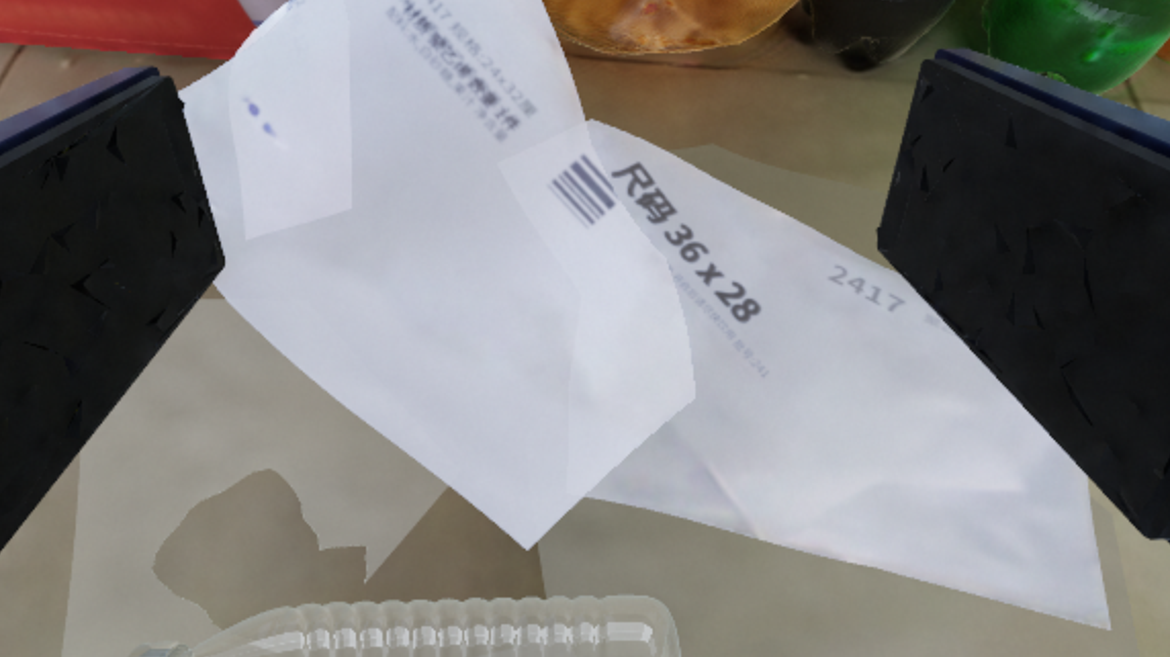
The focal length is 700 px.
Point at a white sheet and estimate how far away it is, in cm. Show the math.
Location: (383, 217)
Endpoints: (250, 323), (596, 157)
Size in pixels = √((596 − 250)² + (323 − 157)²) = 384 px
Physical size ≈ 19.1 cm
Distance = focal length × physical size ÷ size in pixels = 700 × 19.1 ÷ 384 = 34.8 cm
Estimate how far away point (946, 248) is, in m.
0.078
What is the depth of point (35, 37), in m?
0.494
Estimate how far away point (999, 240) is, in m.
0.070
